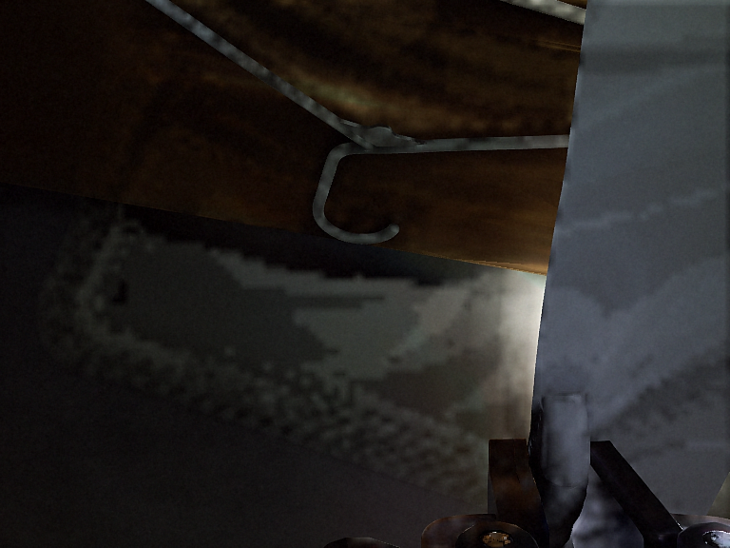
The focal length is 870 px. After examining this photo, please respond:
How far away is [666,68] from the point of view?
100 mm

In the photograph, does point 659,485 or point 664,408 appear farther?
point 659,485

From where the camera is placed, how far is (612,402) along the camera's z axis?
0.15 meters

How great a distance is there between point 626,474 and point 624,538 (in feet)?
0.05

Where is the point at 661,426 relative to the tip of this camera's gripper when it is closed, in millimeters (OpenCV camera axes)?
(24, -10, 6)

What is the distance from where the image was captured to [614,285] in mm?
130

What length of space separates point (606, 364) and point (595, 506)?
25mm

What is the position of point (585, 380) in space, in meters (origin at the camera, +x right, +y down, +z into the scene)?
(0.037, 0.018, 0.145)

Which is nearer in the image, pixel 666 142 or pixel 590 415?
pixel 666 142

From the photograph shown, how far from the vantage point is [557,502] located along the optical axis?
0.15 meters

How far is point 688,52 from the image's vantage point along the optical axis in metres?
0.10

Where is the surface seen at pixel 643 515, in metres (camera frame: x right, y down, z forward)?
(0.043, 0.037, 0.133)

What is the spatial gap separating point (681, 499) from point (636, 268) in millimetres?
97

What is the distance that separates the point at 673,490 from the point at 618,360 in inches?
2.71

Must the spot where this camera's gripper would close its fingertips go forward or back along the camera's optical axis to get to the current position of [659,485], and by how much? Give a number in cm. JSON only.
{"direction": "forward", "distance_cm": 2.7}

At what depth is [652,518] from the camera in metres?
0.13

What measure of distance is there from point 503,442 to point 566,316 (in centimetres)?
3.8

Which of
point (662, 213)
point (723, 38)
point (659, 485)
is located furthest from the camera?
point (659, 485)

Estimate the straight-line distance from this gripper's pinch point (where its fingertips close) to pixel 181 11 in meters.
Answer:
0.35

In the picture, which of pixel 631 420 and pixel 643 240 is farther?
pixel 631 420

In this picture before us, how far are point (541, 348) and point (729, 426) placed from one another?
0.221ft

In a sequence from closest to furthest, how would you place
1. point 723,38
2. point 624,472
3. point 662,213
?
point 723,38 → point 662,213 → point 624,472

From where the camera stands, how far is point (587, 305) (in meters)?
0.13

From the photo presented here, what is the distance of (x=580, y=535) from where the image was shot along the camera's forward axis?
16.0 centimetres

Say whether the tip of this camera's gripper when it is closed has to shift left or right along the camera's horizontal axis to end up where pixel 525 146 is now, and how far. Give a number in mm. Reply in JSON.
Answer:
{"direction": "right", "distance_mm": 55}

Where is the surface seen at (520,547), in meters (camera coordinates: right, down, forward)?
(0.021, 0.037, 0.118)

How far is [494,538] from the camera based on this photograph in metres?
0.12
